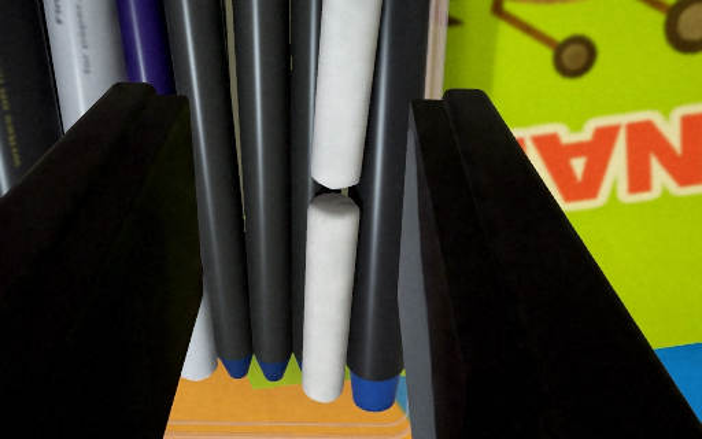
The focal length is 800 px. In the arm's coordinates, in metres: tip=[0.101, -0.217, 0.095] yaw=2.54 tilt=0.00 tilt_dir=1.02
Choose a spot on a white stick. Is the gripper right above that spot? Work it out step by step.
White stick: pixel (350, 73)
Going straight down, the gripper lands at: (317, 43)
Error right in the picture ≈ 0.005 m
Error up in the picture ≈ -0.002 m
Picture right, in the arm's axes = (cos(yaw), sin(yaw)) = (cos(2.54), sin(2.54)) = (-0.824, 0.566)
Picture up, in the arm's axes = (-sin(yaw), cos(yaw)) = (-0.566, -0.824)
Move = error right × picture right + error up × picture up = 0.005 × (-0.824, 0.566) + (-0.002) × (-0.566, -0.824) = (-0.003, 0.004) m
New position = tip + move = (0.101, -0.217) + (-0.003, 0.004) = (0.098, -0.213) m
Distance to move = √((-0.003)² + 0.004²) = 0.005 m
Lined up (within 0.02 m)? 0.005 < 0.02, so yes
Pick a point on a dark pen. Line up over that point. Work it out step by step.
Dark pen: pixel (261, 96)
Going straight down, the gripper lands at: (317, 43)
Error right in the picture ≈ -0.009 m
Error up in the picture ≈ -0.010 m
Picture right, in the arm's axes = (cos(yaw), sin(yaw)) = (cos(2.54), sin(2.54)) = (-0.824, 0.566)
Picture up, in the arm's axes = (-sin(yaw), cos(yaw)) = (-0.566, -0.824)
Move = error right × picture right + error up × picture up = -0.009 × (-0.824, 0.566) + (-0.010) × (-0.566, -0.824) = (0.013, 0.003) m
New position = tip + move = (0.101, -0.217) + (0.013, 0.003) = (0.114, -0.214) m
Distance to move = √(0.013² + 0.003²) = 0.013 m
Already lined up (within 0.02 m)? 0.013 < 0.02, so yes
